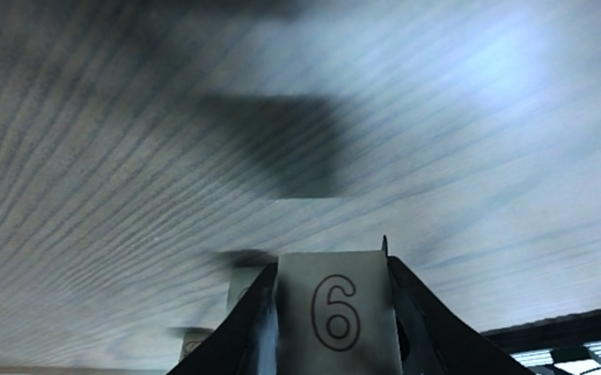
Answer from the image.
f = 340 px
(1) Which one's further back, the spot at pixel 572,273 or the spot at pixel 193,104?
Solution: spot at pixel 572,273
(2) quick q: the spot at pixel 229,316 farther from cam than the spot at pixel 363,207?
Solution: No
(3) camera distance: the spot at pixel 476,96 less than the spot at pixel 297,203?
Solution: Yes
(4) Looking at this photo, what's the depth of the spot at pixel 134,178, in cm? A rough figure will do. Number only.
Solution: 11
